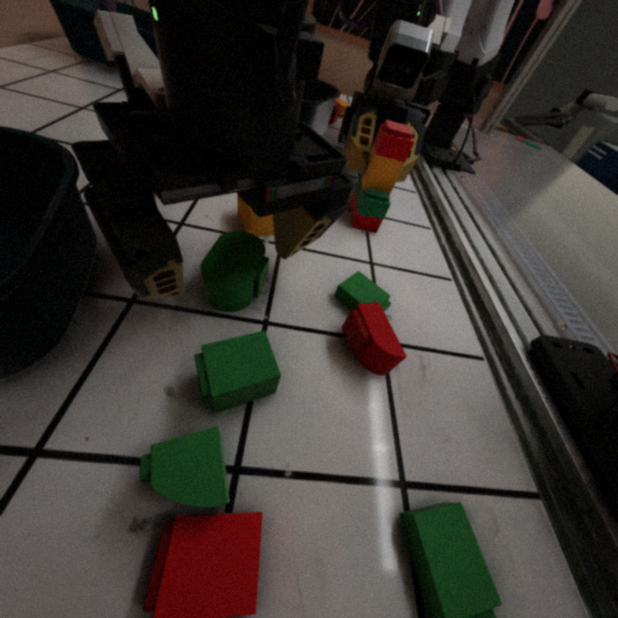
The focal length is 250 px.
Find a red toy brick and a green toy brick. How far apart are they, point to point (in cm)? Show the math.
Red toy brick: at (393, 140), depth ≈ 24.7 cm
Green toy brick: at (457, 582), depth ≈ 11.9 cm
Difference in the image plane ≈ 29.6 cm
Depth difference = 24.7 - 11.9 = 12.8 cm
Total distance = √(difference in the image plane² + depth difference²) = √(29.6² + 12.8²) = 32.2 cm
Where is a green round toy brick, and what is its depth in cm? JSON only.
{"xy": [232, 292], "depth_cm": 18.1}
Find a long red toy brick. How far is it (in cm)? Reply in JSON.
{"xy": [368, 225], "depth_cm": 30.4}
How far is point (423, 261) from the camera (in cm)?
29.9
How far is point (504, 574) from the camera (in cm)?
13.8
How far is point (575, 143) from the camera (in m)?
0.803
